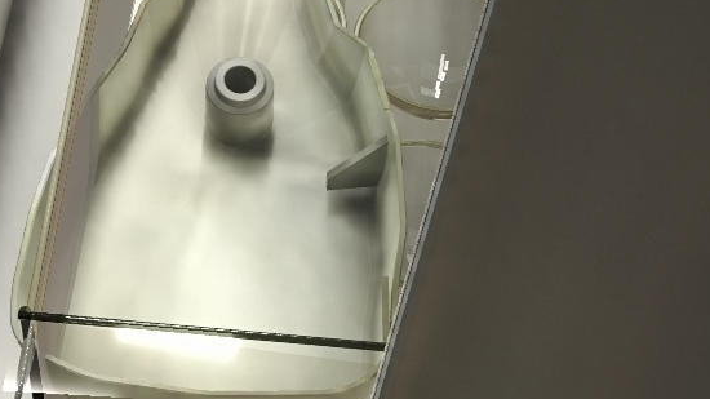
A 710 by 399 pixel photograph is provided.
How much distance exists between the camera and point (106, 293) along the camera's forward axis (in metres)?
0.468

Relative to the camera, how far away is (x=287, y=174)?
0.493 m

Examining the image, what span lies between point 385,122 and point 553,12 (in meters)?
0.242

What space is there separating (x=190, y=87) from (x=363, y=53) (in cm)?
4.2

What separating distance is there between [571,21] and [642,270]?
0.043 m

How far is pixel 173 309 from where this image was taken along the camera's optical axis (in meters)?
0.468

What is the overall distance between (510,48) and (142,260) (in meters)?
0.243

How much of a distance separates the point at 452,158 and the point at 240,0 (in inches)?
10.71

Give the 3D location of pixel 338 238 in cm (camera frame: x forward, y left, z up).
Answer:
(48.3, 0.3, -0.8)

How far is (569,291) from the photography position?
0.896 ft

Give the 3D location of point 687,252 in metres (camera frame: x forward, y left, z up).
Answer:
(0.264, -0.039, -0.006)

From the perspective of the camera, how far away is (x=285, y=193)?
1.606ft

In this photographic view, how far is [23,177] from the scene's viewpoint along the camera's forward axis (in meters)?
0.523

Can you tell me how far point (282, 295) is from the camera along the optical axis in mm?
473

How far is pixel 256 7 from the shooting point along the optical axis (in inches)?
20.59

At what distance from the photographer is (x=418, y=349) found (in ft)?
0.941

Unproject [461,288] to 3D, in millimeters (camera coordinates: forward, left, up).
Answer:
(276, -13, -11)

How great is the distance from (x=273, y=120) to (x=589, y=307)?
230 mm
